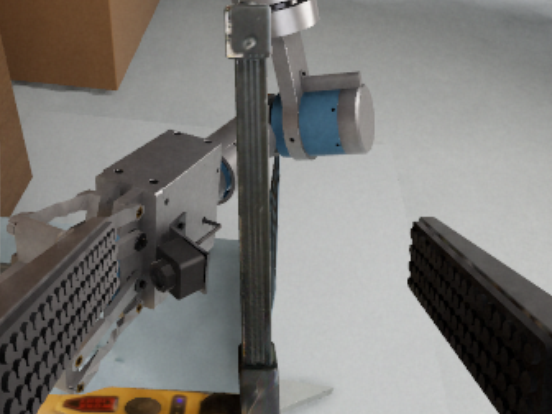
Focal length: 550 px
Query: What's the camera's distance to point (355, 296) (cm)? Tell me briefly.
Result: From where the picture was taken, point (355, 296) is about 103.3 cm away.
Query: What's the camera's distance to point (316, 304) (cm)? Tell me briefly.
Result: From where the picture was taken, point (316, 304) is about 100.9 cm away.
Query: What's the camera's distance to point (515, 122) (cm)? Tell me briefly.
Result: From where the picture was taken, point (515, 122) is about 155.0 cm away.
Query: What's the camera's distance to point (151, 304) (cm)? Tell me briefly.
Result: From where the picture was taken, point (151, 304) is about 33.2 cm away.
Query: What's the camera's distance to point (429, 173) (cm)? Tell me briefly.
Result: From where the picture was taken, point (429, 173) is about 133.7 cm away.
